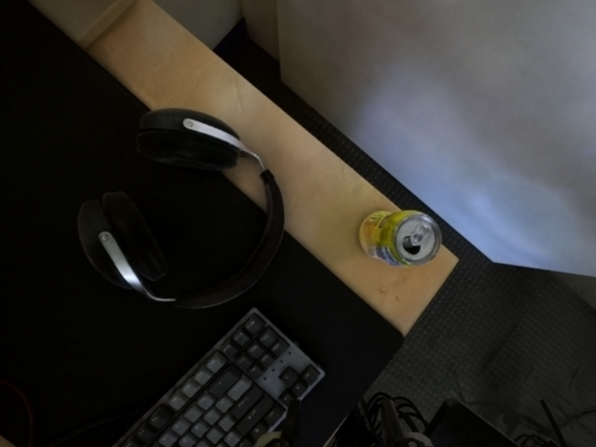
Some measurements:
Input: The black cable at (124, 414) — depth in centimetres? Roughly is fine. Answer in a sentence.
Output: The distance from the camera to the black cable at (124, 414) is 37 centimetres.
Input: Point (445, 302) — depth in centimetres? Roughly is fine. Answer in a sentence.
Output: The distance from the camera to point (445, 302) is 115 centimetres.
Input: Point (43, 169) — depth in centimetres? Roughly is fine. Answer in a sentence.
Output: The distance from the camera to point (43, 169) is 39 centimetres.
